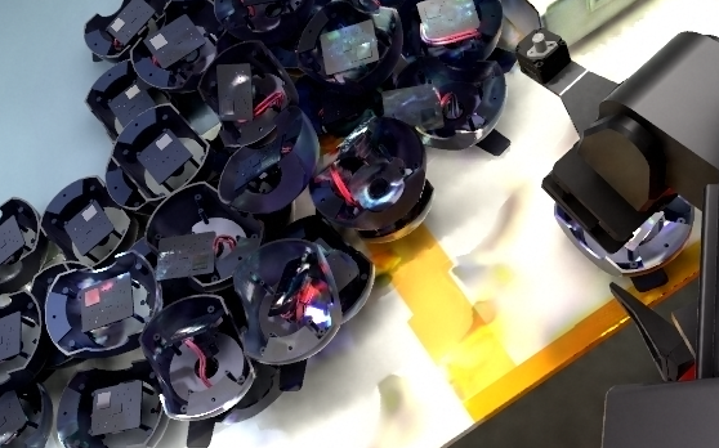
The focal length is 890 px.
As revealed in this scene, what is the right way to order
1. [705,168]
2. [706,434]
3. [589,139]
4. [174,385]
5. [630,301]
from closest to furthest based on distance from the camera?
[706,434], [705,168], [589,139], [630,301], [174,385]

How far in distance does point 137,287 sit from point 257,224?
0.401ft

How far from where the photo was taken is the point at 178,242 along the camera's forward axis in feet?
2.486

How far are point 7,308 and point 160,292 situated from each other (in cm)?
16.4

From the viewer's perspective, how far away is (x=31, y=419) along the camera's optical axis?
0.804 m

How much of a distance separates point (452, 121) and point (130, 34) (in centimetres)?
37.9

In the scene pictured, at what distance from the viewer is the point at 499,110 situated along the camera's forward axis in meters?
0.763

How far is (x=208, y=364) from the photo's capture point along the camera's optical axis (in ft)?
2.468

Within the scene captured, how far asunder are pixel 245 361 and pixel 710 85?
0.432m

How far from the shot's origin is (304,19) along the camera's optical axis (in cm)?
84.9

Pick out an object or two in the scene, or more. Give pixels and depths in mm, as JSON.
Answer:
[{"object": "housing", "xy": [250, 80], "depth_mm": 797}]

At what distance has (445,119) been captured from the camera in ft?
2.660

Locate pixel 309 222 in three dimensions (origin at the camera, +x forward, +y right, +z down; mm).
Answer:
(779, -44, -2)

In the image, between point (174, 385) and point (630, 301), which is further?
point (174, 385)

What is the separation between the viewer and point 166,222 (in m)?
0.783

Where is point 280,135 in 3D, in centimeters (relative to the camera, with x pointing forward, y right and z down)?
(76.3, -6.8, -7.6)

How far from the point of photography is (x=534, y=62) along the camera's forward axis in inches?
22.51

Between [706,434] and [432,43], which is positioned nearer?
[706,434]
